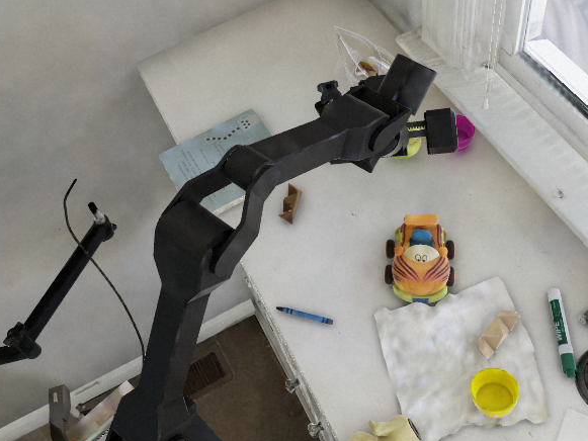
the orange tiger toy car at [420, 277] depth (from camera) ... 932 mm
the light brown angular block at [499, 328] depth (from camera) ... 897 mm
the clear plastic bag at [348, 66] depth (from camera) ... 1115 mm
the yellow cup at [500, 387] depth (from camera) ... 874 mm
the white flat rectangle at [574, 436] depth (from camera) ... 841 mm
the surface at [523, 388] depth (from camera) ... 874 mm
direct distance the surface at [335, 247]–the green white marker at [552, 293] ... 313 mm
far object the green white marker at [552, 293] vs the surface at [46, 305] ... the surface at [46, 305]
